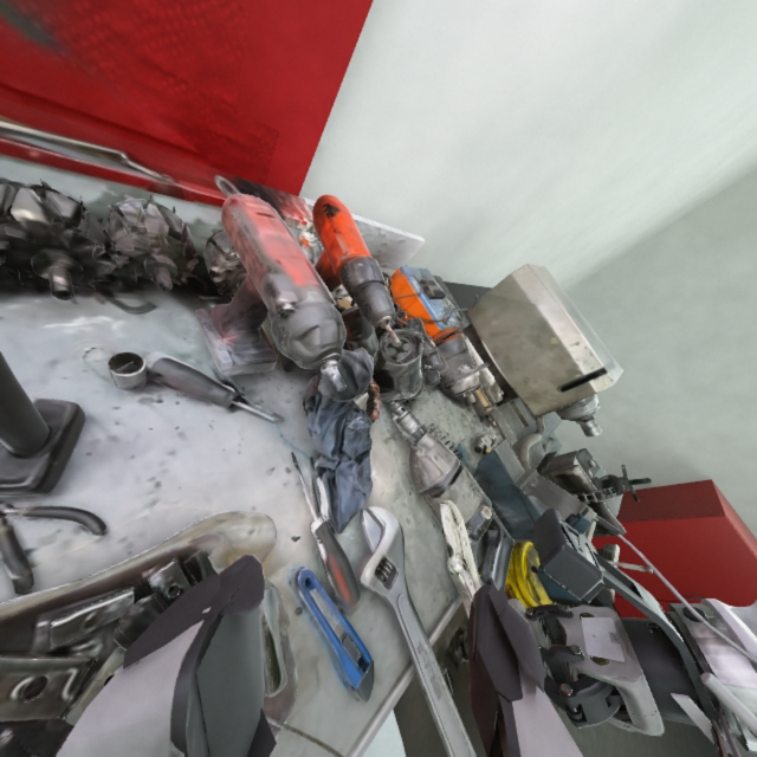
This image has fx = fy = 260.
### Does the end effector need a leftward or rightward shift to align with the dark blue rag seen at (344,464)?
Left, I think.

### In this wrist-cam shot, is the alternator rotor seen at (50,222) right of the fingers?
No

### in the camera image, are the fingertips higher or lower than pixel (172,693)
In the camera image, the fingertips appear higher than pixel (172,693).

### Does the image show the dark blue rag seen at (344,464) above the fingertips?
Yes.

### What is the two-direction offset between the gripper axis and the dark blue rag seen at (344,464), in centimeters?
It's 4.8 cm to the left and 11.1 cm down in the gripper's frame.

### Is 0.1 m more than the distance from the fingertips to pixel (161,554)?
No

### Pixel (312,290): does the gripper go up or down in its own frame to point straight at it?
To aim directly at pixel (312,290), the end effector must shift, in its own frame, up.

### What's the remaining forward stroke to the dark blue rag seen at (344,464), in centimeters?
About 28.7 cm.

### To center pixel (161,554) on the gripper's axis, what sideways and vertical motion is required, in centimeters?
To line the gripper up with pixel (161,554) in its own frame, it should move 20.1 cm to the left and 11.5 cm down.

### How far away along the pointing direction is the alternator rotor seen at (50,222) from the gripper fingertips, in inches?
Roughly 8.0 in ahead of the tips.

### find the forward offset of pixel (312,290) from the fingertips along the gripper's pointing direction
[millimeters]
Close to 177 mm.

